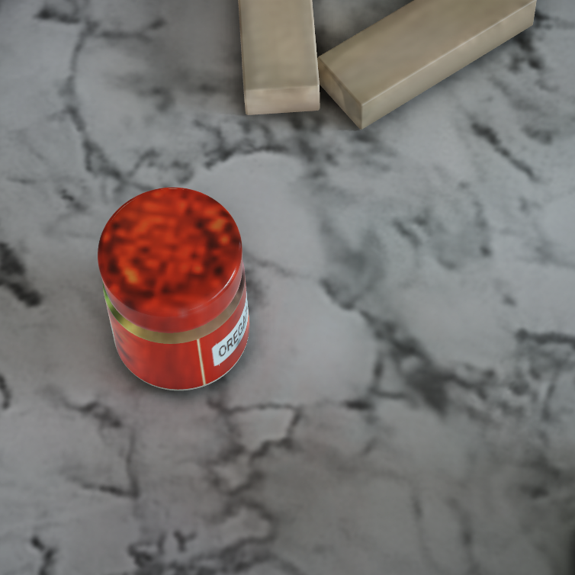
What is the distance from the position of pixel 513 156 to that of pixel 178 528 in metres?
0.17

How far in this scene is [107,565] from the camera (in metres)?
0.53

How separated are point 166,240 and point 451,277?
104mm

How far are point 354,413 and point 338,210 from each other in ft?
0.25

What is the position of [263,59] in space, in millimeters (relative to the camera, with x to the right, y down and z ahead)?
(-8, -78, 600)

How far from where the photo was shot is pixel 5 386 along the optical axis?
0.56 meters

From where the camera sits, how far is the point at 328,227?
58.4 cm

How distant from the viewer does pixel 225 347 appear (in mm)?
541

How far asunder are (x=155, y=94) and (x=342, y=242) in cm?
8.9

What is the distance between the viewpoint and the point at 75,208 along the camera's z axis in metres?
0.59

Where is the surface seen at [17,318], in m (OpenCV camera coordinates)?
(-0.088, 0.010, 0.571)

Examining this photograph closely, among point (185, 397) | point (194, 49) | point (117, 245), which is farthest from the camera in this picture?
point (194, 49)

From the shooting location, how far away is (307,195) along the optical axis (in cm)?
59.1

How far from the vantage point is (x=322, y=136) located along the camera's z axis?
60.3 centimetres

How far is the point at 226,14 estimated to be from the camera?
2.066 ft

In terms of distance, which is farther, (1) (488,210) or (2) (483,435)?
(1) (488,210)

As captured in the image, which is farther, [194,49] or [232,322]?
[194,49]

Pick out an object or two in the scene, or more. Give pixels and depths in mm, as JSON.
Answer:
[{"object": "wooden block", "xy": [415, 56], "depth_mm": 599}]
